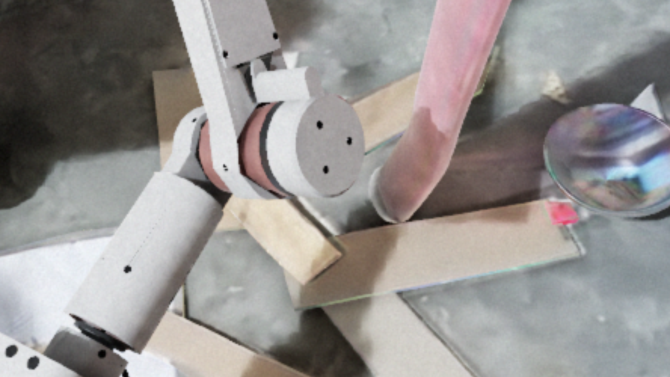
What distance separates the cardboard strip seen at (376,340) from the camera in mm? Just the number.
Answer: 465
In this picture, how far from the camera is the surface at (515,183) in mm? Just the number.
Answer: 518
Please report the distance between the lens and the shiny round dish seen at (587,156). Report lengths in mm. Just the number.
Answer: 518
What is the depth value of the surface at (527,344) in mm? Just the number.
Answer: 460
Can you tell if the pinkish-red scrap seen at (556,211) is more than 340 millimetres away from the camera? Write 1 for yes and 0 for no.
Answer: 1
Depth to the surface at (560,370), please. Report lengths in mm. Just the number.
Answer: 450
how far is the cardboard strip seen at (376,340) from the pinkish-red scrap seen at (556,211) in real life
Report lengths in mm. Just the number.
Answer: 160
